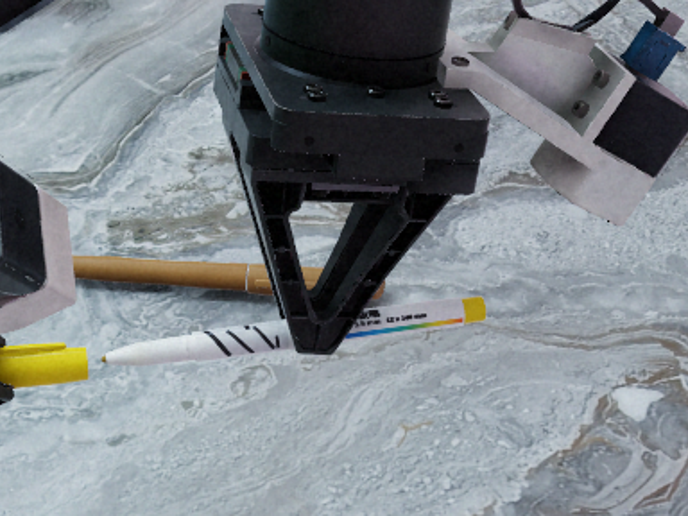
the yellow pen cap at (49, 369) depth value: 53.0 cm
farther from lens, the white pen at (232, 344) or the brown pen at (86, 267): The brown pen
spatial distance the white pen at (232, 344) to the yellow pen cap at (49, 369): 6.0 cm
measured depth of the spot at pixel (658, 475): 65.1 cm
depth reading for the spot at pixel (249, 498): 62.9 cm
